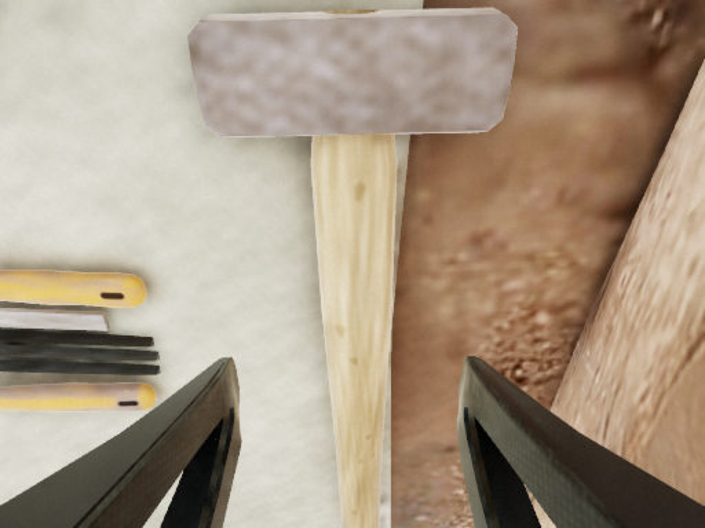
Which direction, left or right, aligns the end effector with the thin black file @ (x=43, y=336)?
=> Left
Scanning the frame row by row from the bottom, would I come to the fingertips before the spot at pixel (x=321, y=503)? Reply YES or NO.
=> NO
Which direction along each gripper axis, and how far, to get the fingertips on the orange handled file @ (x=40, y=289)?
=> 14.3 cm left; 2.3 cm down; 8.1 cm forward
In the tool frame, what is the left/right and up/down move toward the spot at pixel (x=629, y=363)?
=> 11.6 cm right; 3.8 cm down
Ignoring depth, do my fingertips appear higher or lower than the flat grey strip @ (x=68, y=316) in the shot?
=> Lower
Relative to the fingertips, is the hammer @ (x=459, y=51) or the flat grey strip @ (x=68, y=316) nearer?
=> The hammer
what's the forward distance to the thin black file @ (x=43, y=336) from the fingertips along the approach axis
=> 8.7 cm
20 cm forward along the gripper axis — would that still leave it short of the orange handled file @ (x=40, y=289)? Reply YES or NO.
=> NO
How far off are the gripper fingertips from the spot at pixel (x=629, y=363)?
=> 12.9 cm
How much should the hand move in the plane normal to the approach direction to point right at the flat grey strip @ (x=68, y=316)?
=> 14.2 cm left; 4.4 cm down
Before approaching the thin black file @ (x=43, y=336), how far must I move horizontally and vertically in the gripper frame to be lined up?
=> 15.9 cm left; 5.6 cm down
